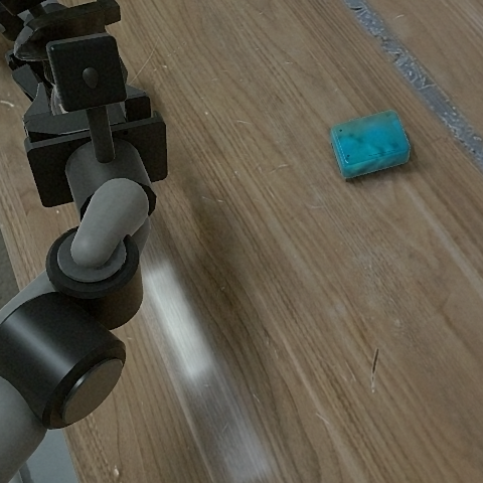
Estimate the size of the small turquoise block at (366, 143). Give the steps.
Physical span ≈ 6.9 cm
Edges: (334, 153), (404, 133)
Span in pixels = √((404 - 334)² + (153 - 133)²) = 73 px
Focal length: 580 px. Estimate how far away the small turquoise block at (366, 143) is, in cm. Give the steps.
Depth = focal length · physical span / span in pixels = 580 · 6.9 / 73 = 54.8 cm
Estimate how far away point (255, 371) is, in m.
0.520
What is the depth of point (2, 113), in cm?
69.3
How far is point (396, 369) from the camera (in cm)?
50.0
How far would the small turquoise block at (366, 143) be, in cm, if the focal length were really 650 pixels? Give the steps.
Depth = focal length · physical span / span in pixels = 650 · 6.9 / 73 = 61.4 cm
